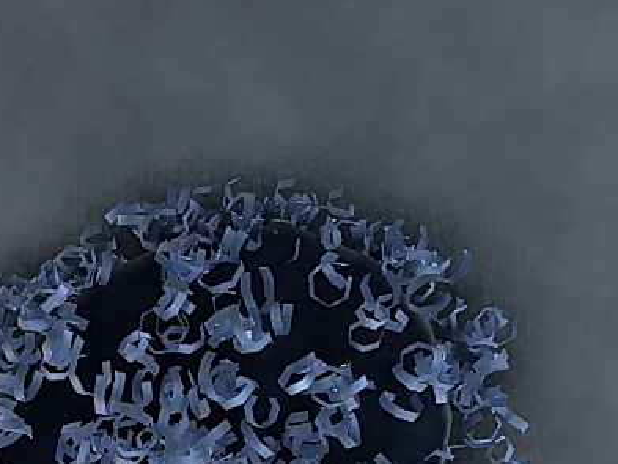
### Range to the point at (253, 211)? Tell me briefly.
The depth of the point at (253, 211) is 17.9cm.

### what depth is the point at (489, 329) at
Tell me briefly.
Measured from the camera, the point at (489, 329) is 17.8cm away.

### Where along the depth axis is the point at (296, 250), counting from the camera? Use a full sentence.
The distance from the camera to the point at (296, 250) is 17.3cm.

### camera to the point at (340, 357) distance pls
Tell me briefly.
The point at (340, 357) lies at roughly 17.2cm from the camera.

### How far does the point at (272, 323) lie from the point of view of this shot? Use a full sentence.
Judging by eye, the point at (272, 323) is 16.8cm from the camera.

